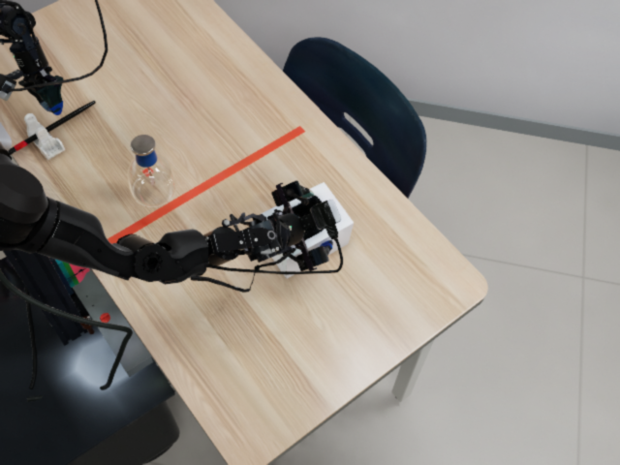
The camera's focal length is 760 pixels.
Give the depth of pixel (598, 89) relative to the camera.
It's roughly 2.34 m from the lens.
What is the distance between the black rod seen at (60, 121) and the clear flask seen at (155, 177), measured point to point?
Close to 0.31 m.
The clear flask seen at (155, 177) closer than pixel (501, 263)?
yes
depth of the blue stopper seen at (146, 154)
1.42 m.
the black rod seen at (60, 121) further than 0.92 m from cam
yes
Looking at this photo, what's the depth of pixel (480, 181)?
I'd say 2.47 m.
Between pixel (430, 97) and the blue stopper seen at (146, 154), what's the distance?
roughly 1.34 m
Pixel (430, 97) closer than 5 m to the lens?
yes
